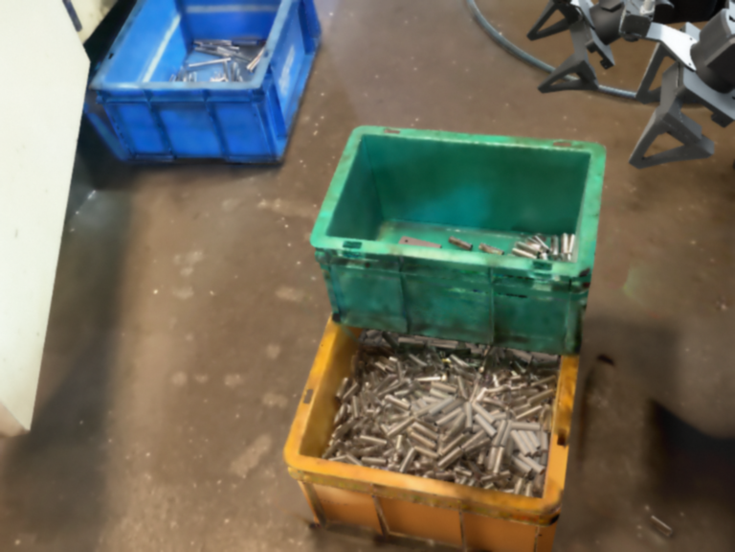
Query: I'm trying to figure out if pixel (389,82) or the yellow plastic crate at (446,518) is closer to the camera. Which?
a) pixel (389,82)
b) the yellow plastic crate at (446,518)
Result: b) the yellow plastic crate at (446,518)
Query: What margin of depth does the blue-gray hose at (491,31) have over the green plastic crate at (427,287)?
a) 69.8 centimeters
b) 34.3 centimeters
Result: a) 69.8 centimeters
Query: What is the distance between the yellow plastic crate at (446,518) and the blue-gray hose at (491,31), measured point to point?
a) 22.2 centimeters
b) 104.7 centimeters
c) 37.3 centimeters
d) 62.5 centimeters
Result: b) 104.7 centimeters
